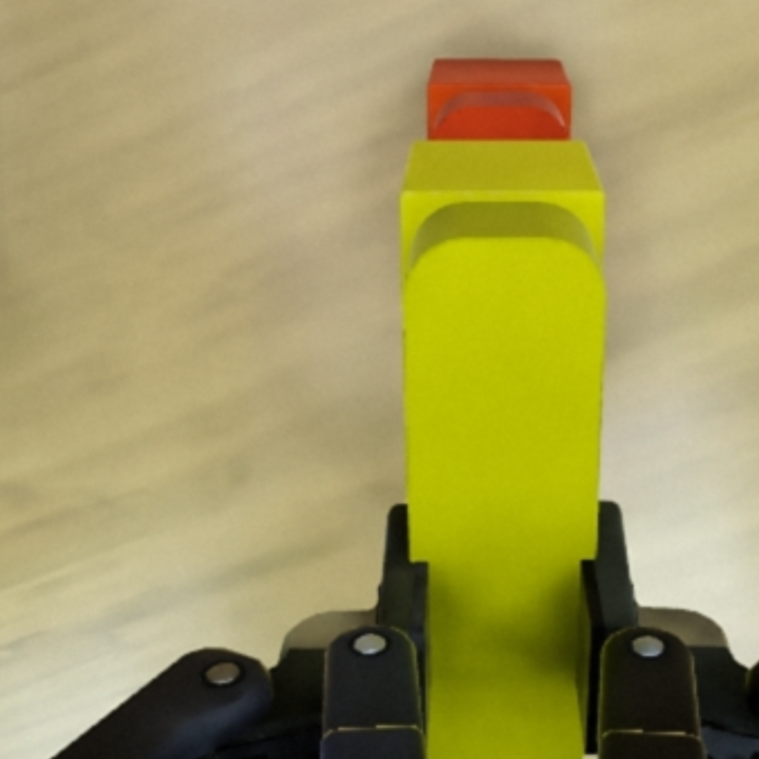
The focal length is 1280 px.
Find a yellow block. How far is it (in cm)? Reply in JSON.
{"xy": [482, 256], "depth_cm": 17.4}
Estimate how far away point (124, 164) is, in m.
0.319
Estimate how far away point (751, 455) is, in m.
0.346
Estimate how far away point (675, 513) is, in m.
0.353
